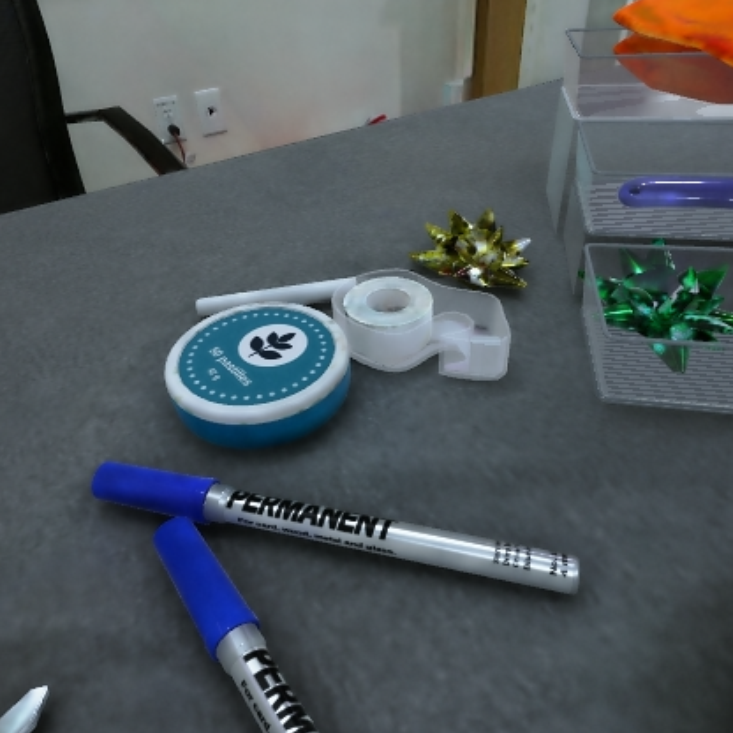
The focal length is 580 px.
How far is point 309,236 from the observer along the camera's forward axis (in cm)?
37.3

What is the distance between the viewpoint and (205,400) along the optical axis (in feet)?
0.732

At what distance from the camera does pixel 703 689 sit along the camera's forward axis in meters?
0.158

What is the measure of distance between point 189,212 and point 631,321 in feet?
0.991

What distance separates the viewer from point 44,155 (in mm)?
991

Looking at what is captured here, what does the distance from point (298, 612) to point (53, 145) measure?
1051 mm

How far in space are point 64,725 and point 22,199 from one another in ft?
3.564

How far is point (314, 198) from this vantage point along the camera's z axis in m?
0.420

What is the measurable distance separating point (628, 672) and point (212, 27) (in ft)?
5.596

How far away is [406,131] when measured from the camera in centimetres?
52.8

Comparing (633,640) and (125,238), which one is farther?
(125,238)

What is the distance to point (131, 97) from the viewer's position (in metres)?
1.472

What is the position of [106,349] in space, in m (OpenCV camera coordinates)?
(-0.130, -0.009, 0.288)

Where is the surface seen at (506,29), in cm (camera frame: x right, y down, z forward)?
(42.8, -103.6, 174.5)

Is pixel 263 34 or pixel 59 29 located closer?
pixel 59 29

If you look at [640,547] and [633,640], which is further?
[640,547]

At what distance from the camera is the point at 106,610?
0.182m

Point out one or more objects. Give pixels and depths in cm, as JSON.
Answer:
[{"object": "gold bow", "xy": [464, 258], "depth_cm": 31.8}, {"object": "silver marker", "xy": [488, 561], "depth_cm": 17.8}, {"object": "green bow", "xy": [696, 323], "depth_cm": 23.9}, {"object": "clear tray", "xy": [619, 194], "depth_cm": 26.5}, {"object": "small clear tape roll", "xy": [404, 312], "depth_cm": 26.4}]
